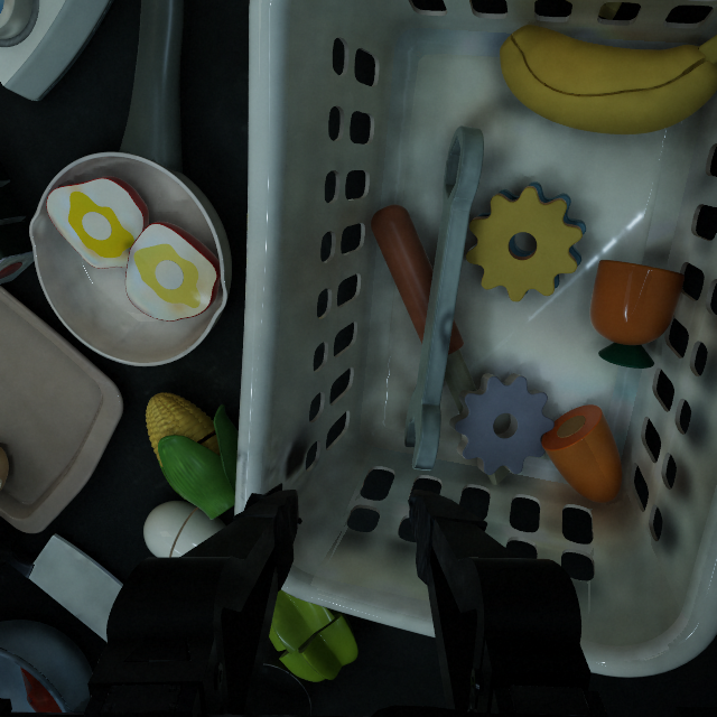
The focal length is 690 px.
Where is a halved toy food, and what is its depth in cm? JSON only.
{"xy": [183, 282], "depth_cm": 37.0}
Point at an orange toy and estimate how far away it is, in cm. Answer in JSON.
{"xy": [648, 294], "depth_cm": 29.6}
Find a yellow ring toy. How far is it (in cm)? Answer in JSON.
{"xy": [536, 211], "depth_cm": 31.3}
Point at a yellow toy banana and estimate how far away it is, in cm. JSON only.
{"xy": [673, 87], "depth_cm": 27.1}
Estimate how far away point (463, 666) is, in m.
0.166
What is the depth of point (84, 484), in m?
0.451
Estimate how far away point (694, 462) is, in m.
0.269
